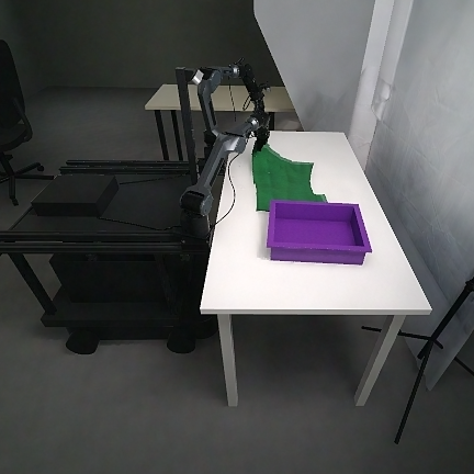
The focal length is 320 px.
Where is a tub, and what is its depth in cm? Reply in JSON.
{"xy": [303, 222], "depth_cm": 130.3}
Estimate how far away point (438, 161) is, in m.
1.39
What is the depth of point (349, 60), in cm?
190.9
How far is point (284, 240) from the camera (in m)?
1.21
